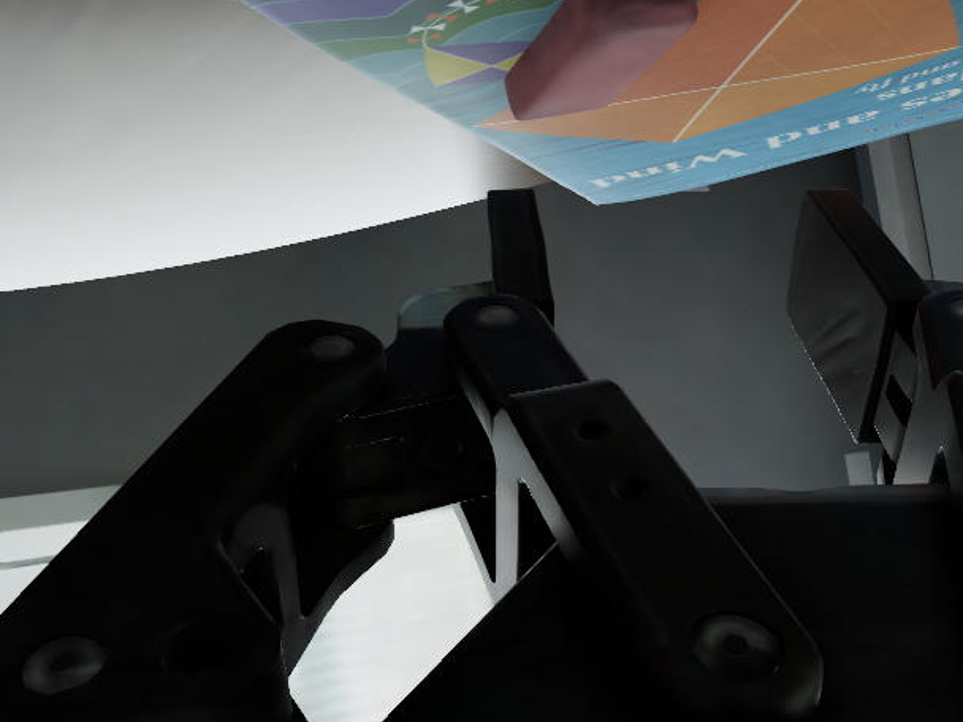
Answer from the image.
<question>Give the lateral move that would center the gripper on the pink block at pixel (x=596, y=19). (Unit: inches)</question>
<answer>0.3 inches to the left.</answer>
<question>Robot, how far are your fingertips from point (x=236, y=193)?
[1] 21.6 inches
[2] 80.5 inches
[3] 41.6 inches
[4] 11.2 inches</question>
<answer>4</answer>
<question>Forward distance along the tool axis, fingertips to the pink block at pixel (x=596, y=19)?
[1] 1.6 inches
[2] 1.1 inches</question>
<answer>2</answer>
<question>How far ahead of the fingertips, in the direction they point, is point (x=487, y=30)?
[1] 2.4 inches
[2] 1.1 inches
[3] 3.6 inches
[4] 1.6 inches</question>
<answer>4</answer>
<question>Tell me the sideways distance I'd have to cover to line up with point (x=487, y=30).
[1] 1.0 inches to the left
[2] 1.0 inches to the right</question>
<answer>1</answer>
